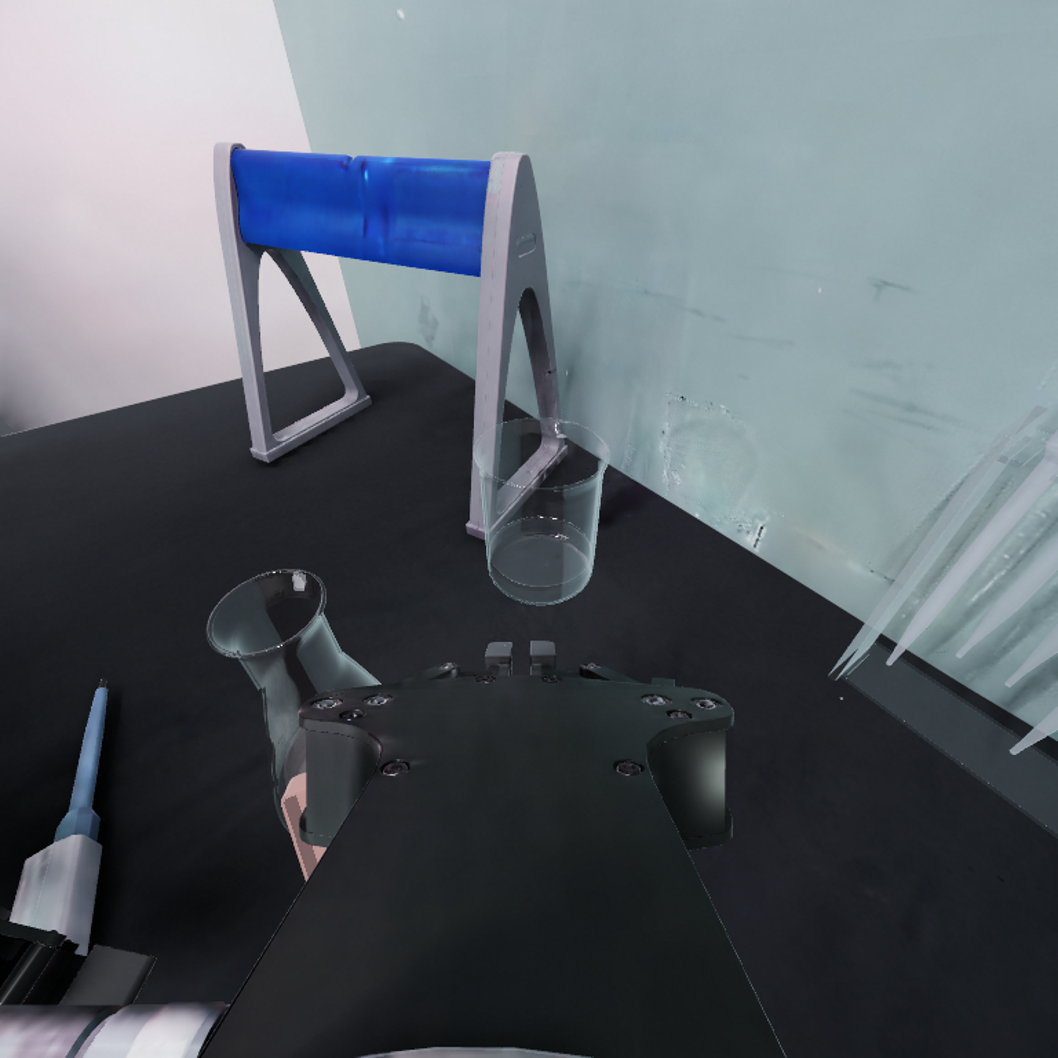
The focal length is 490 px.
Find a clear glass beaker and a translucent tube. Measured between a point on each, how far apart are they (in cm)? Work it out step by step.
Clear glass beaker: at (529, 557), depth ≈ 34.5 cm
Translucent tube: at (1039, 571), depth ≈ 22.9 cm
Gap across the image ≈ 23.9 cm
Depth gap = 34.5 - 22.9 = 11.6 cm
Distance = √(gap across the image² + depth gap²) = √(23.9² + 11.6²) = 26.6 cm
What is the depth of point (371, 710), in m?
0.10
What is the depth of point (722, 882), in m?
0.25
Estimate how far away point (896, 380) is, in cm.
29.3
